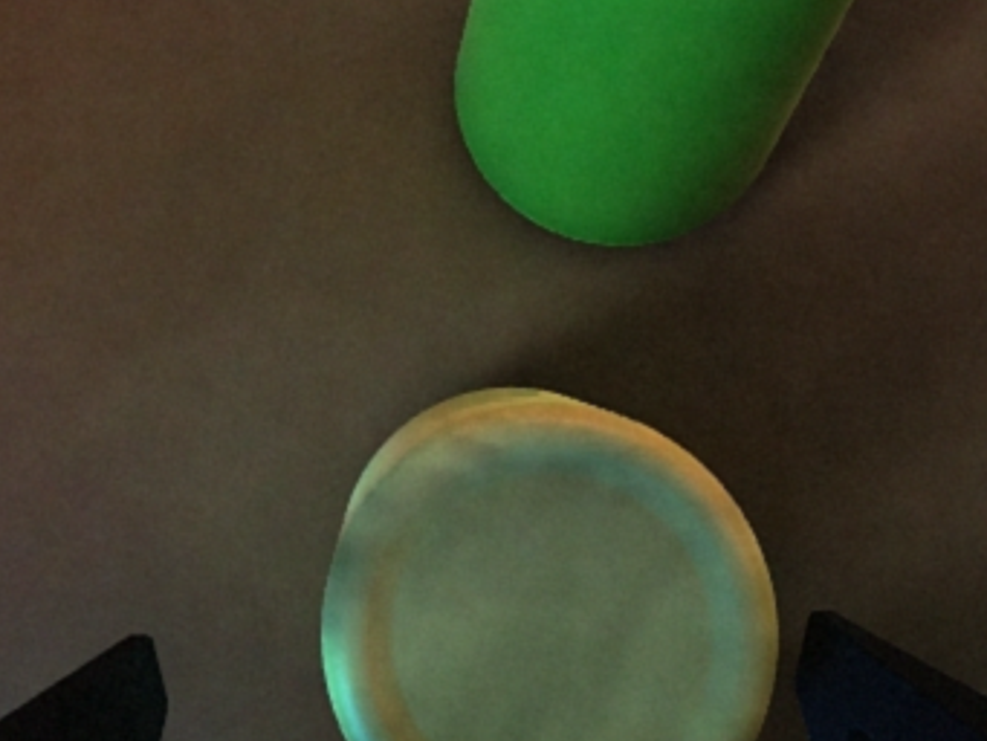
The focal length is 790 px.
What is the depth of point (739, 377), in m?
0.181
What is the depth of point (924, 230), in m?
0.184
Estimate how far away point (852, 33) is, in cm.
18.9
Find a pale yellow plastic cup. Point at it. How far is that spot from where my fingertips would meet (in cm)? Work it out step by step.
Where the fingertips would meet: pixel (478, 659), depth: about 11.0 cm
Pale yellow plastic cup: pixel (548, 571), depth: about 9.3 cm
Ahead = object depth - fingertip depth = 9.3 - 11.0 = -1.7 cm
Right of the fingertips: about 0.8 cm
Down from the fingertips: about -1.6 cm
Total distance = sqrt(ahead^2 + right^2 + down^2) = sqrt((-1.7)^2 + 0.8^2 + (-1.6)^2) = 2.5 cm
